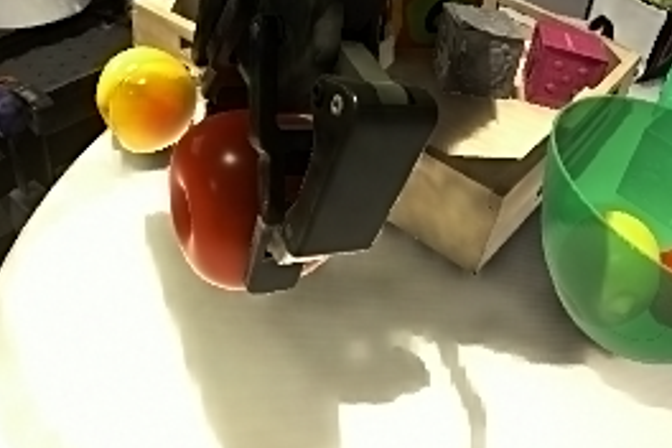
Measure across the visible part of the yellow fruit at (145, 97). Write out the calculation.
Physical size ≈ 5.5 cm
Edge pixels: (112, 132), (180, 63)
Size in pixels = √((180 - 112)² + (132 - 63)²) = 97 px
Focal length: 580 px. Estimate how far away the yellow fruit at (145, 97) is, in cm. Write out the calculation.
Depth = focal length × physical size / size in pixels = 580 × 5.5 / 97 = 32.9 cm
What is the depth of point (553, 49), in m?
0.40
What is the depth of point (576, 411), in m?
0.23
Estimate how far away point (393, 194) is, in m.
0.17
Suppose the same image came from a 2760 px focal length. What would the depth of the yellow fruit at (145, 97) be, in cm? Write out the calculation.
Depth = focal length × physical size / size in pixels = 2760 × 5.5 / 97 = 156.5 cm
